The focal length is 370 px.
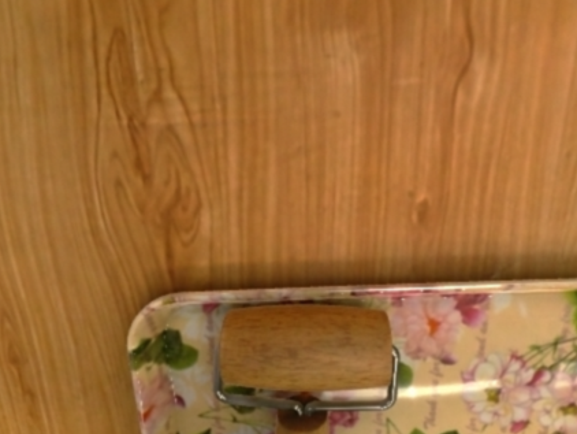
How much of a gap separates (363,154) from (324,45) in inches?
1.65

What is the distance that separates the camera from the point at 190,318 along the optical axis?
0.531ft

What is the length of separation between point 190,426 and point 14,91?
15.9 cm

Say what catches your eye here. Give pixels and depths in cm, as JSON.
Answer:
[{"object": "wooden rolling pin", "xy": [360, 347], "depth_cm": 12.1}]

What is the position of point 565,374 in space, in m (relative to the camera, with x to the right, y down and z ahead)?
(0.125, 0.071, 0.159)

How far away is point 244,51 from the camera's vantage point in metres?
0.143

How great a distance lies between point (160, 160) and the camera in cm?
15.3

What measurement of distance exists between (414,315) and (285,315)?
6.2 cm

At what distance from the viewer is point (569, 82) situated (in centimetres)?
14.0

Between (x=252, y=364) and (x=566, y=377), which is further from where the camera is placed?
(x=566, y=377)

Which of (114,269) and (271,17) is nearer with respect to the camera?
(271,17)

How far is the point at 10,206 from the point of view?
160mm

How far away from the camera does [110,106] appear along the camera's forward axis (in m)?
0.150

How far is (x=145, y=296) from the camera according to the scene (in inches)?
6.49

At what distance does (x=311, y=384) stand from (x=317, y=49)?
0.393 feet

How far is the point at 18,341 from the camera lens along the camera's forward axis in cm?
17.2

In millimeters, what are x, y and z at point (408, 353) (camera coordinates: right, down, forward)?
(54, 61, 161)

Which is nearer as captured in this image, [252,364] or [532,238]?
[252,364]
